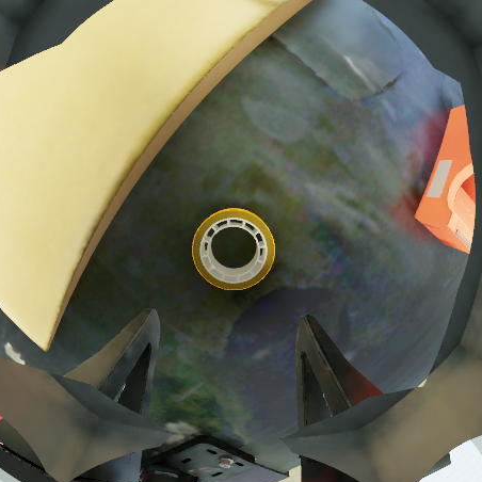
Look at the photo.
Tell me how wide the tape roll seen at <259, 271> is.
1.6 in.
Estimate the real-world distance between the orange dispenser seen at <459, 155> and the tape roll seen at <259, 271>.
5.8 in.
